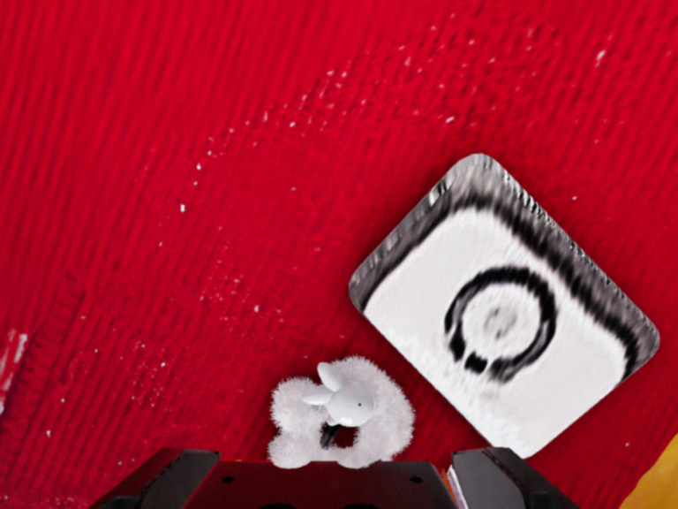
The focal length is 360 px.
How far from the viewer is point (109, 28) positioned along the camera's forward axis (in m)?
0.152

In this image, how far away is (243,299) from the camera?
0.162 meters

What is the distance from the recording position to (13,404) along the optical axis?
0.168m

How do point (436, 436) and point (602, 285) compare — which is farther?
point (436, 436)

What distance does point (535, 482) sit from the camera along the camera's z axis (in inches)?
3.18

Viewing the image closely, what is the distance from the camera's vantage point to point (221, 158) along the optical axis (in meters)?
0.156

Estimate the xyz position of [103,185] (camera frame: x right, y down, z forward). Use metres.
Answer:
(-0.104, -0.031, 0.158)

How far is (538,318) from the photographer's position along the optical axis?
146 mm

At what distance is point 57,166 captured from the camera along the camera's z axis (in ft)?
0.517

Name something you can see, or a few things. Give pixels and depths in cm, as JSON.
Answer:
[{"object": "white fluffy scrunchie", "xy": [377, 420], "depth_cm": 15.0}]

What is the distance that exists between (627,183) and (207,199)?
0.604ft

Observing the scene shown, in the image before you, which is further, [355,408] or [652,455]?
[652,455]

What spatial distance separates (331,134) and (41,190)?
0.131 metres

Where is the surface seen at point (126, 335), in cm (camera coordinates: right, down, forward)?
(-9.8, 3.7, 16.4)

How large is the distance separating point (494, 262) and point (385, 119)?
0.248 feet

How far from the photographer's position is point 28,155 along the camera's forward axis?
0.157 metres

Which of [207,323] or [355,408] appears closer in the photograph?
[355,408]

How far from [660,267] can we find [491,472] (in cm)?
13.2
